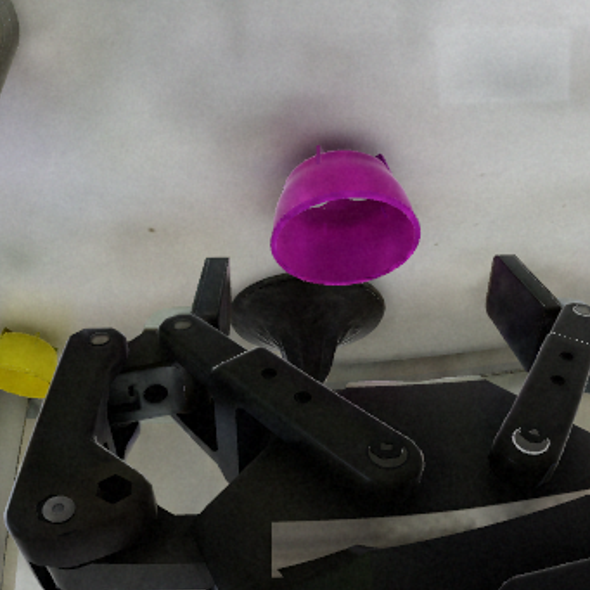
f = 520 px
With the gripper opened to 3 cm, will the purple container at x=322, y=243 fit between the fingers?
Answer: no
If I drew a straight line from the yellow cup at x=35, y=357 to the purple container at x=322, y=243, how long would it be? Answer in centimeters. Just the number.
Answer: 22.1
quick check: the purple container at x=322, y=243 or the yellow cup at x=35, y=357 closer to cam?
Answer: purple container
